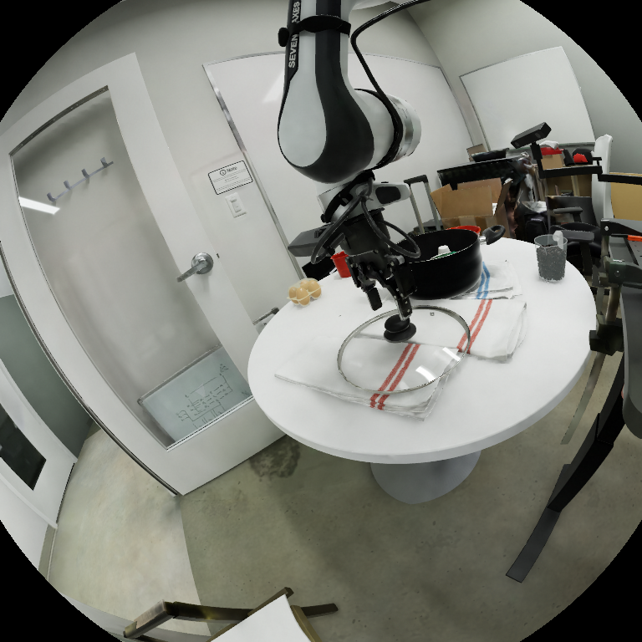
From the lid at pixel (404, 367), how far is the spot at pixel (314, 525)?
[1] 863 millimetres [2] 2477 millimetres [3] 509 millimetres [4] 1462 millimetres
Answer:
[1] 863 millimetres
Looking at this photo, what's the depth of the lid at pixel (404, 367)?
[1] 3162 millimetres [2] 366 millimetres [3] 751 millimetres [4] 1541 millimetres
Answer:
[2] 366 millimetres
Find the depth of the white towel at pixel (320, 375).
[1] 863 millimetres [2] 465 millimetres
Answer:
[2] 465 millimetres
More than 300 millimetres between the camera and the spot at pixel (280, 135)?
[1] No [2] Yes
Answer:
[1] No
The spot at pixel (313, 338) and the spot at pixel (235, 502): how much farther off is the second one?
[1] 251 millimetres [2] 401 millimetres
Answer:
[2] 401 millimetres
